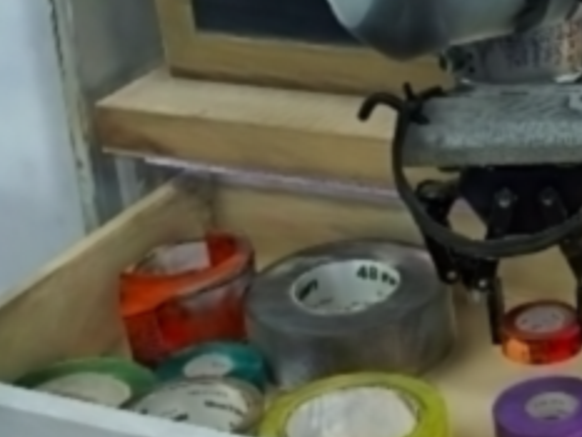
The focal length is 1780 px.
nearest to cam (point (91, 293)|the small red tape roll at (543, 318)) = the small red tape roll at (543, 318)
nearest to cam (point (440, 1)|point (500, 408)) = point (440, 1)
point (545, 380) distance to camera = 1121 mm
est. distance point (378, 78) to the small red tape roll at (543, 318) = 237 mm
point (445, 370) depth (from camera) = 1189 mm
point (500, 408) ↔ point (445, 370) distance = 96 mm
